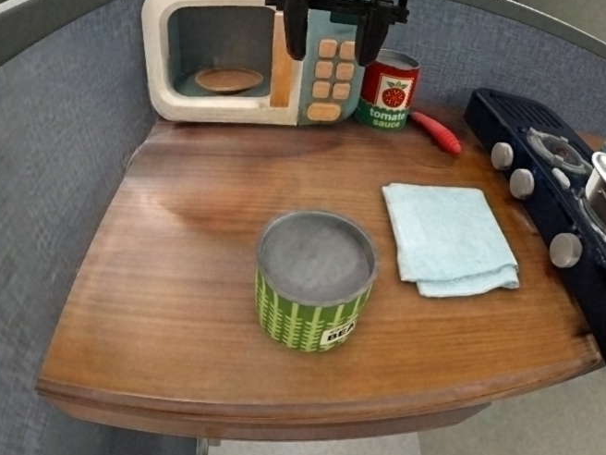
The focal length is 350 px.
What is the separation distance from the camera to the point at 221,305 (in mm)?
211

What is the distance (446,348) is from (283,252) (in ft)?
0.394

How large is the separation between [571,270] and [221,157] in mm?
330

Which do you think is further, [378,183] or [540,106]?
[540,106]

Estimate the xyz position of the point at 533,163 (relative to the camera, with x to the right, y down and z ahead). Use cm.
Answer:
(22.9, -6.2, 29.7)

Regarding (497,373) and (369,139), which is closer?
(497,373)

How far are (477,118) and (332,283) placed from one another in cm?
34.3

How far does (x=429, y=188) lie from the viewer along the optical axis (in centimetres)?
30.4

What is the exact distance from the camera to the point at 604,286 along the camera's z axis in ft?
0.669

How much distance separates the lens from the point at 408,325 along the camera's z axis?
21.3 cm

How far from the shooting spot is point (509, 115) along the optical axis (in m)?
0.374

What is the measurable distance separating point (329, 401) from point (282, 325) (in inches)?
1.97

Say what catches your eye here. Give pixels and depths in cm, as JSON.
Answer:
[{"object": "blue cloth", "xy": [454, 239], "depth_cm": 26.1}, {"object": "red fork", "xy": [448, 143], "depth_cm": 35.9}]

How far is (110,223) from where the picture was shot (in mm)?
247

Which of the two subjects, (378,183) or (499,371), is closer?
(499,371)

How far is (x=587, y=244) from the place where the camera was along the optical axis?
225 millimetres

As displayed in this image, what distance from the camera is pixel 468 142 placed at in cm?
38.9

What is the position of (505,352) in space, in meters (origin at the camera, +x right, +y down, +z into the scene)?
(0.136, 0.085, 0.202)
